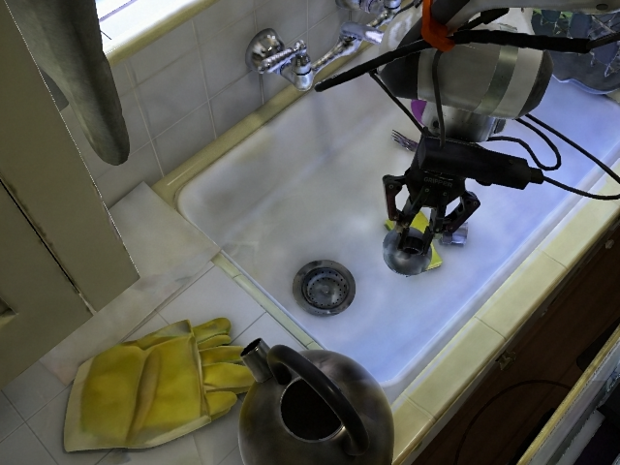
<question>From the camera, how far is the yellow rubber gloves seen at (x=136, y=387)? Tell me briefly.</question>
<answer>Roughly 0.802 m.</answer>
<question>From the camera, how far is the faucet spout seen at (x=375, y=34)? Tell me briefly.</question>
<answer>Roughly 0.934 m.</answer>
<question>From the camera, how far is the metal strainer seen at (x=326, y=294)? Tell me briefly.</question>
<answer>Roughly 1.151 m.</answer>
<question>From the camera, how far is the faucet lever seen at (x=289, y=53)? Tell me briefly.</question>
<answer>Roughly 0.911 m.</answer>
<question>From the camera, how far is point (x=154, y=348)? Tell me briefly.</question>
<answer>Roughly 0.830 m.</answer>
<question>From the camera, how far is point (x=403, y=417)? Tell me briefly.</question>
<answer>Roughly 0.826 m.</answer>
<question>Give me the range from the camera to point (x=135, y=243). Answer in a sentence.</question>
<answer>The depth is 0.960 m.</answer>
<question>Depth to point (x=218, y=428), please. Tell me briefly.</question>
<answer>0.823 m, roughly.</answer>
